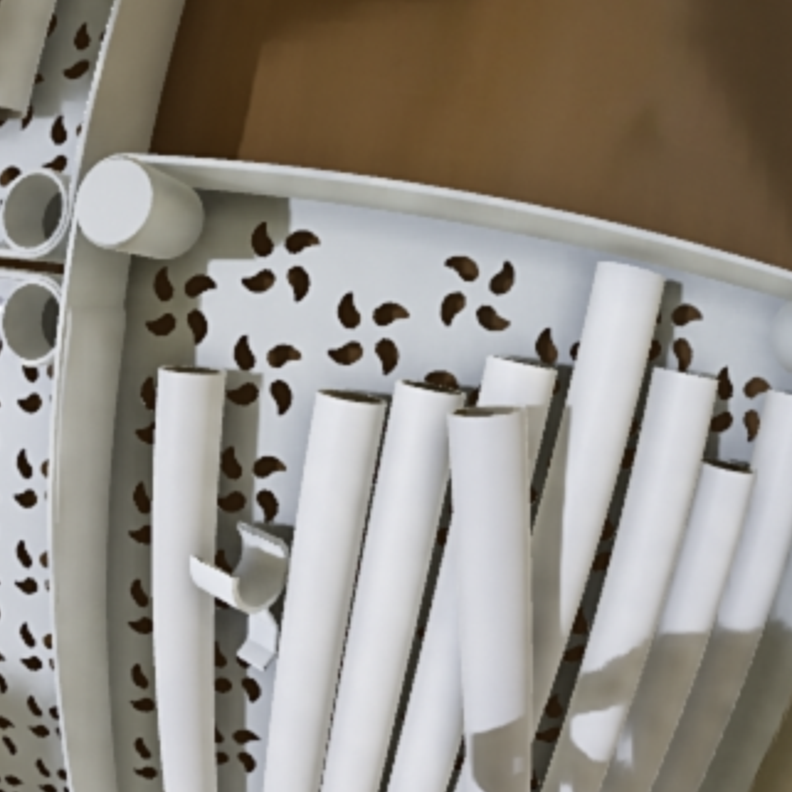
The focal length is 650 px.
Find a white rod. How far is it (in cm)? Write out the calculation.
Position in the image: (484, 650)
Opposite edges: (461, 668), (532, 664)
Apparent size = sqrt((532 - 461)**2 + (668 - 664)**2) = 71 px
Physical size ~ 1.7 cm
Depth = focal length * physical size / apparent size = 650 * 1.7 / 71 = 15.6 cm
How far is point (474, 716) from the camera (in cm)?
14.8
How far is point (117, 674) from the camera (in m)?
0.180
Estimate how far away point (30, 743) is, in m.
0.187
